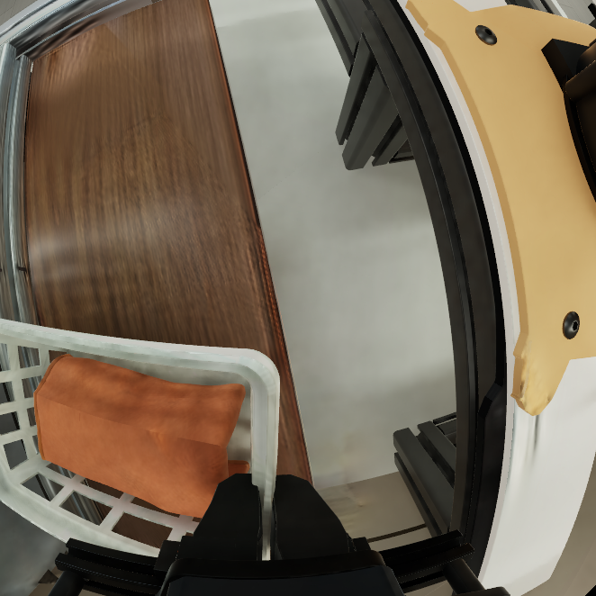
Q1. What's the range from the camera to the orange cloth at (142, 439)? Use centimetres.
A1. 11

Q2. how far away is the spot at (214, 541) from the camera in this shot
Use centimetres.
A2. 6

Q3. What is the direct line distance between the spot at (215, 320) and the orange cloth at (142, 439)? Use centimetres.
A3. 9

Q4. Give me the range from the camera to the spot at (105, 575). Use centimetres.
A4. 4

Q5. camera-to-spot at (215, 320) minus camera-to-spot at (19, 369)? Use centimetres.
A5. 6

Q6. distance the spot at (214, 541) and the spot at (8, 404)
Use centimetres.
A6. 13

Q7. Checking: how far is the spot at (220, 83) from the spot at (19, 369)? Use centimetres.
A7. 20

